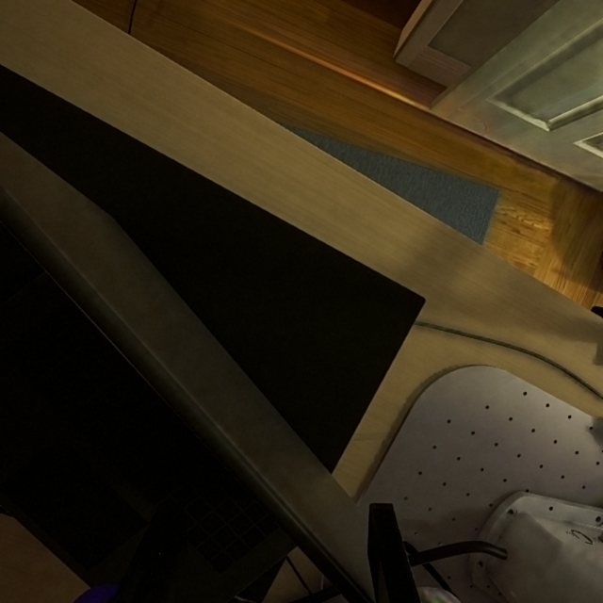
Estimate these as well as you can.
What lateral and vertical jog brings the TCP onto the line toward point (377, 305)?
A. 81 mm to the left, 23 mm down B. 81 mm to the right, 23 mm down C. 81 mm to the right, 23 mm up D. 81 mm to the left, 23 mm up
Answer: C.
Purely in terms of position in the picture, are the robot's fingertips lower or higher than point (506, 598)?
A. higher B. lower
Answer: A.
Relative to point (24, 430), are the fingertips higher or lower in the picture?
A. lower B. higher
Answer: A.
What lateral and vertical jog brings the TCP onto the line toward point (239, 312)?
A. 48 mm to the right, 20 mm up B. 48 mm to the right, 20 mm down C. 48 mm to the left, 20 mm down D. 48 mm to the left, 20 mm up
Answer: D.
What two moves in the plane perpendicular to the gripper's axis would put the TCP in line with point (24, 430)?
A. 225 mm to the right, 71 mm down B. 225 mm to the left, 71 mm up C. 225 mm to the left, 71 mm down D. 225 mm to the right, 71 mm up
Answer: C.
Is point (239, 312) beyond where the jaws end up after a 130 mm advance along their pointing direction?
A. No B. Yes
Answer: B.
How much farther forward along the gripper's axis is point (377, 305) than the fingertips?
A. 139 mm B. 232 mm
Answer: B.
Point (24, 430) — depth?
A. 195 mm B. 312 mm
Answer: B.
